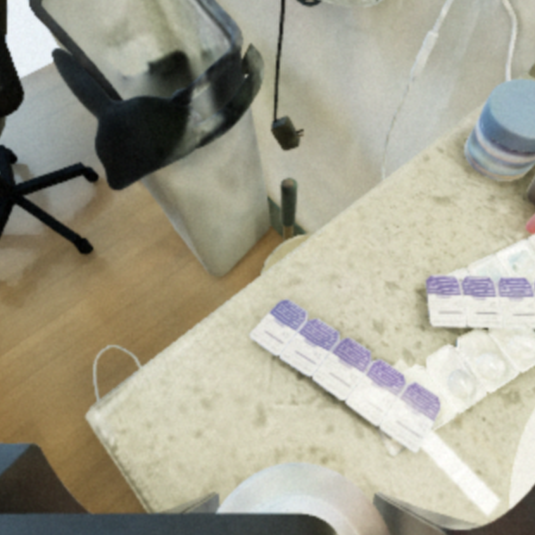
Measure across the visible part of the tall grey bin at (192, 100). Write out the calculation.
Actual span ≈ 37.1 cm
Edges: (94, 144), (263, 69)
Span in pixels = √((263 - 94)² + (144 - 69)²) = 185 px
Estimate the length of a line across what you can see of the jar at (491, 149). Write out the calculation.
Actual span ≈ 6.4 cm
Edges: (467, 138), (530, 168)
Span in pixels = √((530 - 467)² + (168 - 138)²) = 70 px
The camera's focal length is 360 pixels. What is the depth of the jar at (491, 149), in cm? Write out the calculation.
Distance = focal length · actual span / span in pixels = 360 · 6.4 / 70 = 32.9 cm
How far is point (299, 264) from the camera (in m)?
0.314
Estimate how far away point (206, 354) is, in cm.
28.4
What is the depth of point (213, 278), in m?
1.297
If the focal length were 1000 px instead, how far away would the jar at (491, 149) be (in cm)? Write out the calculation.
Distance = focal length · actual span / span in pixels = 1000 · 6.4 / 70 = 91.4 cm
